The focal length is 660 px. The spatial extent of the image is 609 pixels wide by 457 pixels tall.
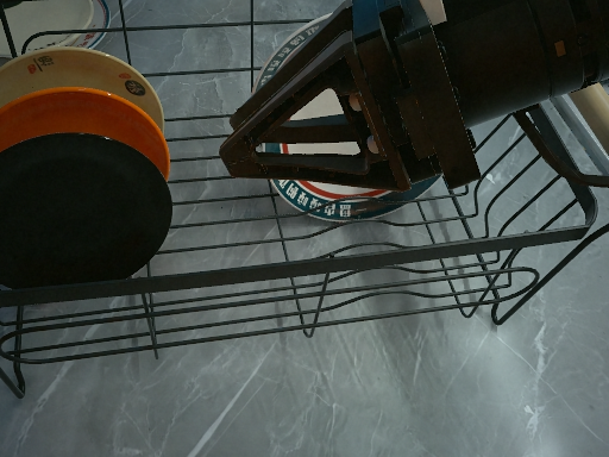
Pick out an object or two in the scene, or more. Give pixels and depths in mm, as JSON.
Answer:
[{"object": "black dish rack", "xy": [456, 245], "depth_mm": 416}]

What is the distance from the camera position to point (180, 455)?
471 mm

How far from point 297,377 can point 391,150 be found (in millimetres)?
297

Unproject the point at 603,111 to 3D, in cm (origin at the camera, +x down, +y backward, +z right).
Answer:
(-7.8, -43.9, 19.9)

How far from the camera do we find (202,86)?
28.40 inches

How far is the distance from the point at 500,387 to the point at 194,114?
40.2 cm

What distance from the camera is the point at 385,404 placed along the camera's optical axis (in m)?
0.510

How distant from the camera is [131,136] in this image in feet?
1.744

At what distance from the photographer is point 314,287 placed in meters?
0.571

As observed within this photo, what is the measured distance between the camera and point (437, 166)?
27.2 centimetres

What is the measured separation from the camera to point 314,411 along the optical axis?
1.644 feet

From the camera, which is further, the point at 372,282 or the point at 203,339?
the point at 372,282

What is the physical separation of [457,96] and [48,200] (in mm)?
345

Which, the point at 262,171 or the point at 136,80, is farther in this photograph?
the point at 136,80

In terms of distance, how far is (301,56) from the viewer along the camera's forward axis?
29.9 cm

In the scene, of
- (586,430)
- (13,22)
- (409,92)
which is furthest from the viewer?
(13,22)

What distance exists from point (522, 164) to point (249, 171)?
474 millimetres

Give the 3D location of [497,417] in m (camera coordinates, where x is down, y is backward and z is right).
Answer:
(0.147, -0.513, 0.150)
